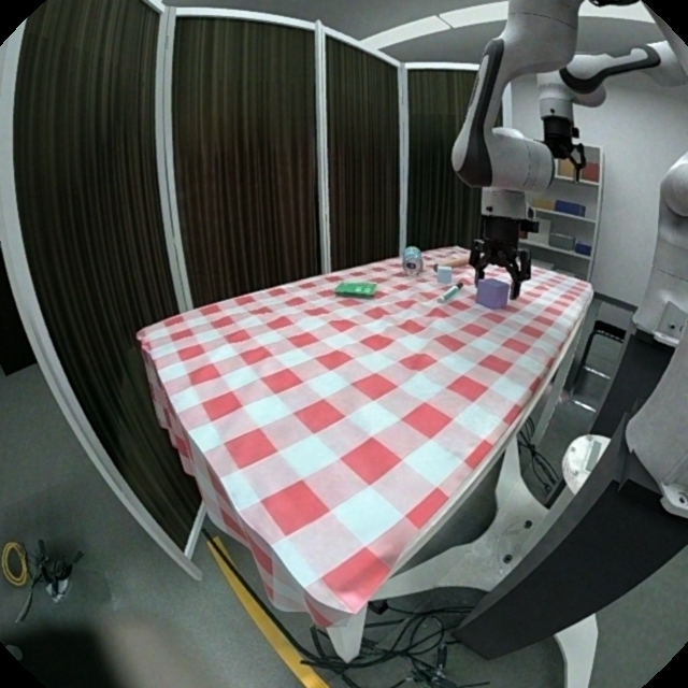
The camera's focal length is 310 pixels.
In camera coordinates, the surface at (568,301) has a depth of 26 inches.
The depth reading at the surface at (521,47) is 9 inches.
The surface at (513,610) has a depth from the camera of 14 inches.
